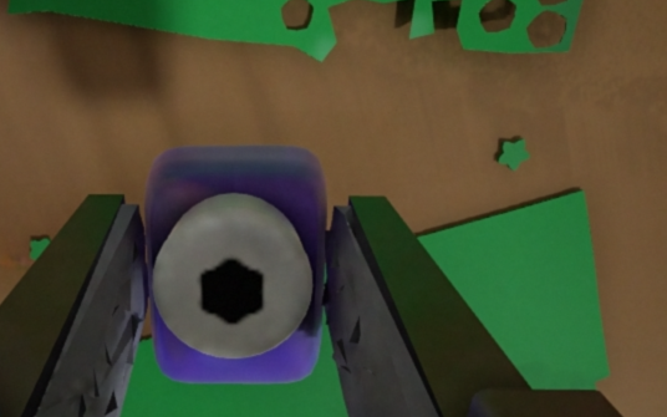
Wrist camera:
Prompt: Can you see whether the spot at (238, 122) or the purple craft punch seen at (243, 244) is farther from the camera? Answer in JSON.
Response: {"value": "spot at (238, 122)"}

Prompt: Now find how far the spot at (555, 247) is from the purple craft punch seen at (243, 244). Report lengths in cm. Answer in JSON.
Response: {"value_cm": 11.9}

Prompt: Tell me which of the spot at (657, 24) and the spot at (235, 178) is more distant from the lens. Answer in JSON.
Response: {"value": "spot at (657, 24)"}

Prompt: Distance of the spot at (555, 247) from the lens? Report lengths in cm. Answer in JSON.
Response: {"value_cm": 15.2}

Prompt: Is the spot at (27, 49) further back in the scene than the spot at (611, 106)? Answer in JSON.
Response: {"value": false}

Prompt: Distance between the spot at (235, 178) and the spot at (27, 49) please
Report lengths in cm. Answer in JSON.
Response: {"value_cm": 9.2}

